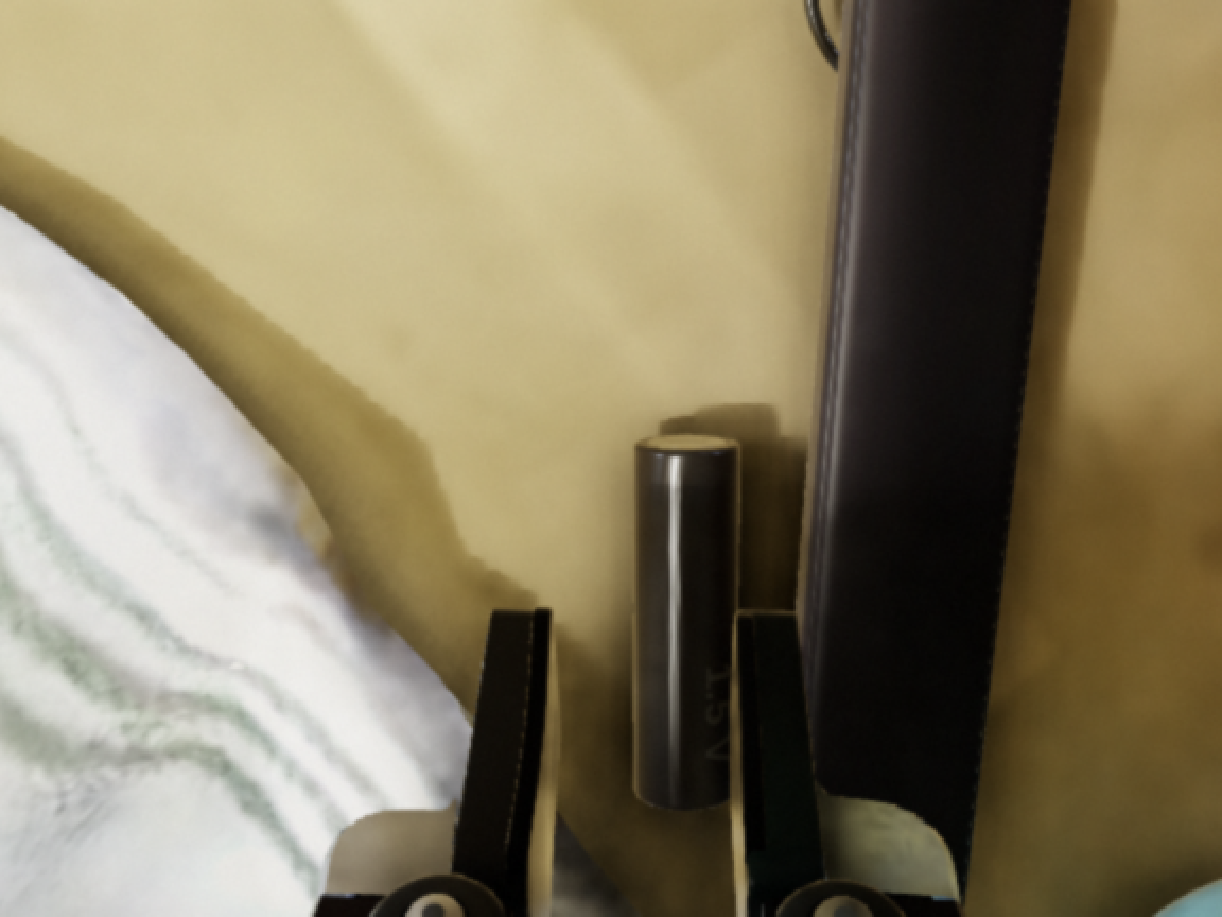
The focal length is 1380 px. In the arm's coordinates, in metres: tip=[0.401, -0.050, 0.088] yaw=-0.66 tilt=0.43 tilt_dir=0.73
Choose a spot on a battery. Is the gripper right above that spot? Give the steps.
Battery: at (667, 561)
Spot straight below the gripper: (627, 589)
Error right in the image ≈ 0.004 m
Error up in the image ≈ 0.007 m
Image right, in the arm's axes = (cos(yaw), sin(yaw)) = (cos(-0.66), sin(-0.66)) = (0.790, -0.613)
Image up, in the arm's axes = (-sin(yaw), cos(yaw)) = (0.613, 0.790)
Move = error right × image right + error up × image up = 0.004 × (0.790, -0.613) + 0.007 × (0.613, 0.790) = (0.007, 0.003) m
New position = tip + move = (0.401, -0.050) + (0.007, 0.003) = (0.408, -0.047) m
Distance to move = √(0.007² + 0.003²) = 0.008 m
Lined up (within 0.02 m)? 0.008 < 0.02, so yes
